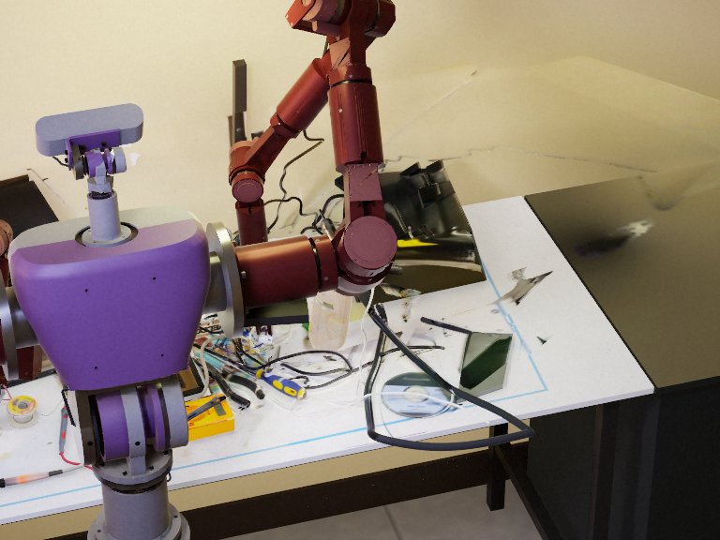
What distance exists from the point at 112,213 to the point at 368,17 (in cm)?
50.5

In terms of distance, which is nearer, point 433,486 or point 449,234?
point 449,234

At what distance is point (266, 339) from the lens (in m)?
3.623

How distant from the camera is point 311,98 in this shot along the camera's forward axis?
3.363 meters

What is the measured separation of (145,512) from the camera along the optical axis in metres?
3.293

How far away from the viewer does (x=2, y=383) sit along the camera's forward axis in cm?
341.9

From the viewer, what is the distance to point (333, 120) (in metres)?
3.204

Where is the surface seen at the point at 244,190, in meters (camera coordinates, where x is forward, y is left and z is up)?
(3.447, 0.185, 0.127)

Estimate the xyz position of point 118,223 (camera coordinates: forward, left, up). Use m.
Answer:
(3.095, 0.347, 0.067)

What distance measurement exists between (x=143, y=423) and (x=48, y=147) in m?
0.436

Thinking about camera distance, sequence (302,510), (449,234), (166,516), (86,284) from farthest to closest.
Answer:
(302,510) > (449,234) > (166,516) > (86,284)

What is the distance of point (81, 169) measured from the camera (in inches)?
119.69

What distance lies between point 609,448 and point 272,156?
2.643 ft

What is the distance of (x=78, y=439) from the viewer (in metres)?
3.216

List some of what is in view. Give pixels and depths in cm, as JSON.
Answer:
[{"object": "solder spool", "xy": [25, 412], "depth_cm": 355.2}, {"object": "green grey slab", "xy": [480, 368], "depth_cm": 367.0}, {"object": "soldering iron", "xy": [30, 478], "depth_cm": 344.8}, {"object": "blue yellow screwdriver", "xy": [288, 384], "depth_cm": 361.1}, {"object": "black-handled pliers", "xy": [254, 385], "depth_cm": 362.6}]

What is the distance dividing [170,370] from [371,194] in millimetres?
393

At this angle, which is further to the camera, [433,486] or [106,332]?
[433,486]

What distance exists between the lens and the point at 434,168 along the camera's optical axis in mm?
3912
